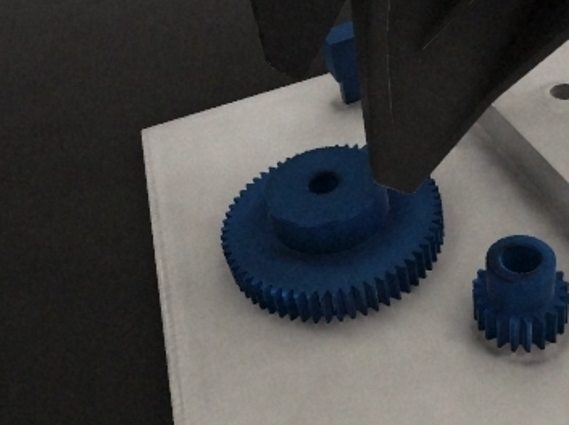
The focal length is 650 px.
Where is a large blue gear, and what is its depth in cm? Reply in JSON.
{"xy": [331, 253], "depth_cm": 16.9}
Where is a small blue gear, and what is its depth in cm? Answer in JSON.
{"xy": [532, 295], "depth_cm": 14.1}
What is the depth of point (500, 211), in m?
0.186
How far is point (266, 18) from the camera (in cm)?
17.6
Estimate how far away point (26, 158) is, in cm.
25.9
